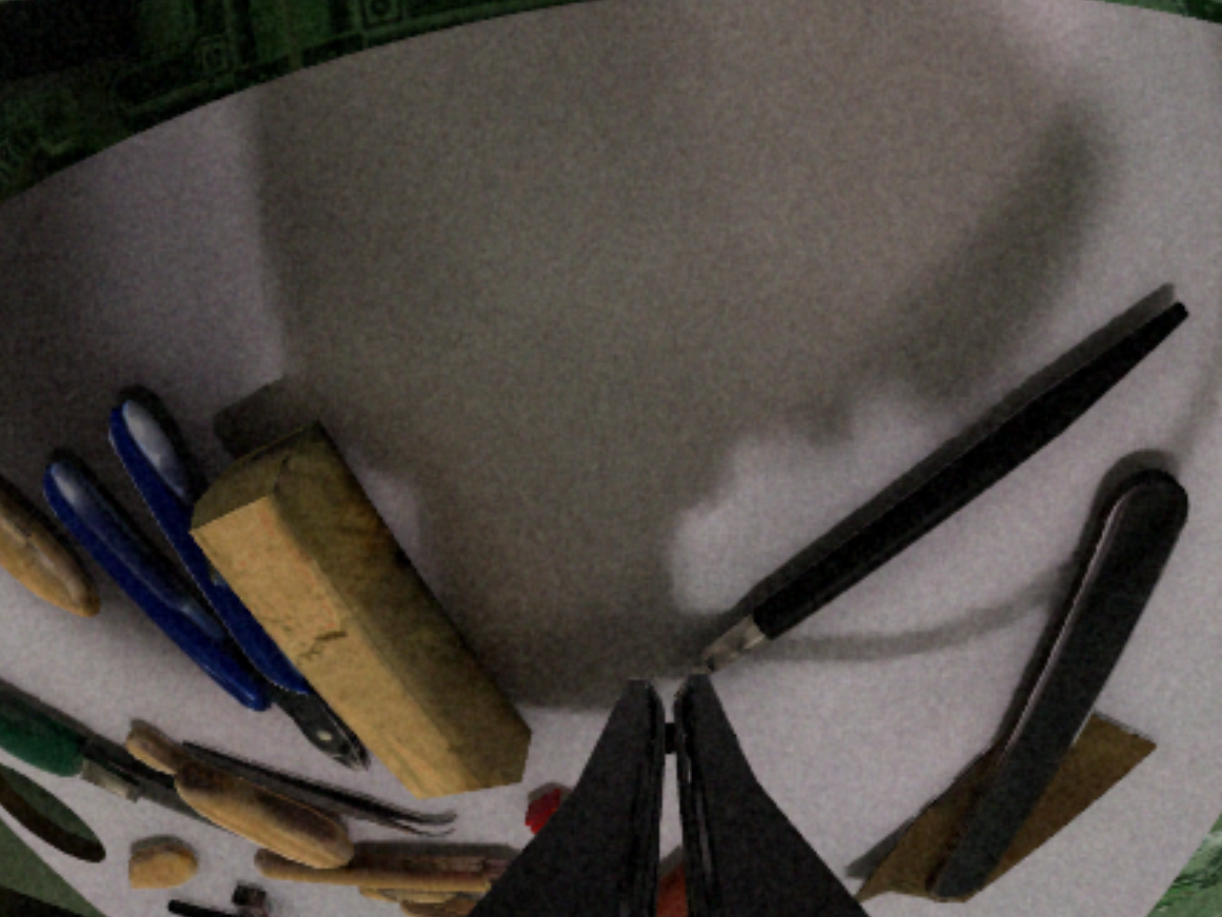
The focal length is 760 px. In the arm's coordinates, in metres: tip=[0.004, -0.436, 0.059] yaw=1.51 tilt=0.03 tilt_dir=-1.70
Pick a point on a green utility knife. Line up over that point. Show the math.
Green utility knife: pixel (72, 755)
Going straight down, the gripper lands at: (680, 576)
Error right in the image: about -0.217 m
Error up in the image: about -0.081 m
Image right, in the arm's axes = (cos(yaw), sin(yaw)) = (cos(1.51), sin(1.51)) = (0.061, 0.998)
Image up, in the arm's axes = (-sin(yaw), cos(yaw)) = (-0.998, 0.061)
Move = error right * image right + error up * image up = -0.217 * (0.061, 0.998) + (-0.081) * (-0.998, 0.061) = (0.068, -0.222) m
Target = tip + move = (0.004, -0.436) + (0.068, -0.222) = (0.072, -0.658) m
Length of the move = sqrt(0.068^2 + (-0.222)^2) = 0.232 m
Lined up already (within 0.02 m)? 0.232 >= 0.02, so no
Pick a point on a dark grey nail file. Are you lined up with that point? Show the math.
Dark grey nail file: pixel (1100, 641)
Going straight down, the gripper lands at: (680, 576)
Error right in the image: about 0.100 m
Error up in the image: about -0.013 m
Image right, in the arm's axes = (cos(yaw), sin(yaw)) = (cos(1.51), sin(1.51)) = (0.061, 0.998)
Image up, in the arm's axes = (-sin(yaw), cos(yaw)) = (-0.998, 0.061)
Move = error right * image right + error up * image up = 0.100 * (0.061, 0.998) + (-0.013) * (-0.998, 0.061) = (0.019, 0.099) m
Target = tip + move = (0.004, -0.436) + (0.019, 0.099) = (0.023, -0.337) m
Length of the move = sqrt(0.019^2 + 0.099^2) = 0.101 m
Lined up (within 0.02 m)? 0.101 >= 0.02, so no
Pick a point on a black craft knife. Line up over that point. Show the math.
Black craft knife: pixel (1052, 418)
Going straight down, the gripper lands at: (680, 576)
Error right in the image: about 0.068 m
Error up in the image: about 0.044 m
Image right, in the arm's axes = (cos(yaw), sin(yaw)) = (cos(1.51), sin(1.51)) = (0.061, 0.998)
Image up, in the arm's axes = (-sin(yaw), cos(yaw)) = (-0.998, 0.061)
Move = error right * image right + error up * image up = 0.068 * (0.061, 0.998) + 0.044 * (-0.998, 0.061) = (-0.040, 0.071) m
Target = tip + move = (0.004, -0.436) + (-0.040, 0.071) = (-0.036, -0.365) m
Length of the move = sqrt((-0.040)^2 + 0.071^2) = 0.081 m
Lined up already (within 0.02 m)? 0.081 >= 0.02, so no
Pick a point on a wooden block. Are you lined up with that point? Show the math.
Wooden block: pixel (392, 687)
Going straight down, the gripper lands at: (680, 576)
Error right in the image: about -0.059 m
Error up in the image: about -0.012 m
Image right, in the arm's axes = (cos(yaw), sin(yaw)) = (cos(1.51), sin(1.51)) = (0.061, 0.998)
Image up, in the arm's axes = (-sin(yaw), cos(yaw)) = (-0.998, 0.061)
Move = error right * image right + error up * image up = -0.059 * (0.061, 0.998) + (-0.012) * (-0.998, 0.061) = (0.008, -0.060) m
Target = tip + move = (0.004, -0.436) + (0.008, -0.060) = (0.012, -0.496) m
Length of the move = sqrt(0.008^2 + (-0.060)^2) = 0.061 m
Lined up (within 0.02 m)? 0.061 >= 0.02, so no
